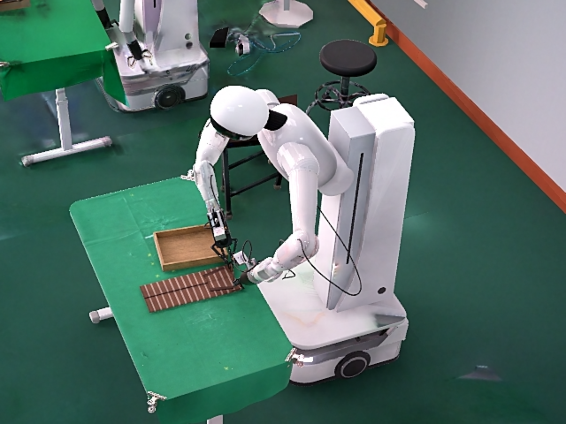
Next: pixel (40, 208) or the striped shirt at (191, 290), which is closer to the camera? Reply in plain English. the striped shirt at (191, 290)
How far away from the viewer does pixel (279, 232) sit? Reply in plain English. It's about 5.37 metres away.
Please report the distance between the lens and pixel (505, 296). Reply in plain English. Maybe 5.10 metres.
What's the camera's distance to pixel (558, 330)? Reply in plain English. 4.95 metres or so.
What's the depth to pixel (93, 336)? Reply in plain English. I'd say 4.76 metres.
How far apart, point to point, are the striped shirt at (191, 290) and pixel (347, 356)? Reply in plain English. Roughly 0.87 metres.
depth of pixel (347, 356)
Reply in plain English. Pixel (347, 356) sits about 4.53 metres away.
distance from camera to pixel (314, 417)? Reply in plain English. 4.47 metres or so.
